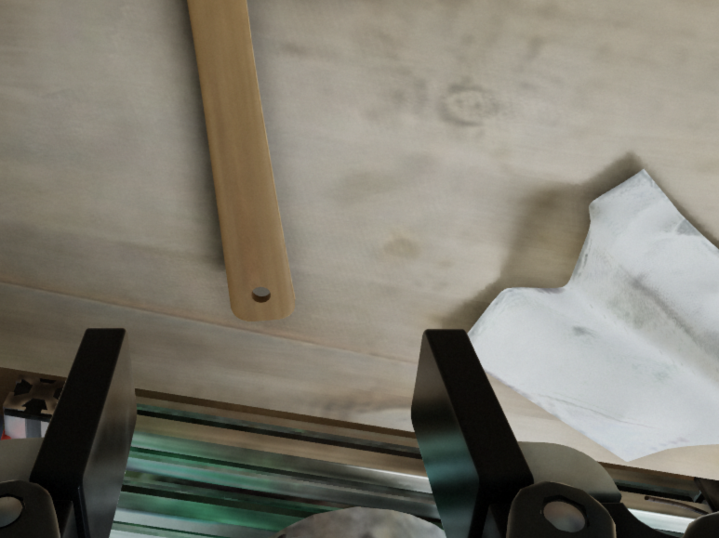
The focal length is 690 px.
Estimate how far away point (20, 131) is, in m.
0.30
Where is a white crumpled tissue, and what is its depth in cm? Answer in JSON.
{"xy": [618, 365], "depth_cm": 33.6}
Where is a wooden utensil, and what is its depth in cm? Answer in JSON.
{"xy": [219, 13], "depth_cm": 25.1}
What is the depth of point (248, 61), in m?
0.26
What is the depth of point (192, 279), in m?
0.34
